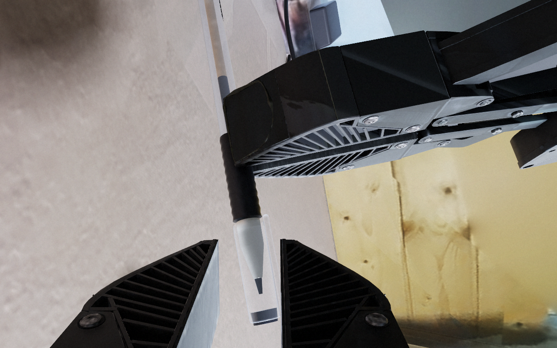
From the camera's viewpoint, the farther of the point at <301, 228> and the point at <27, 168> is the point at <301, 228>.
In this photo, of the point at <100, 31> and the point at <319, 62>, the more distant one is the point at <100, 31>.
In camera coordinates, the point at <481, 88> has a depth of 0.131 meters.
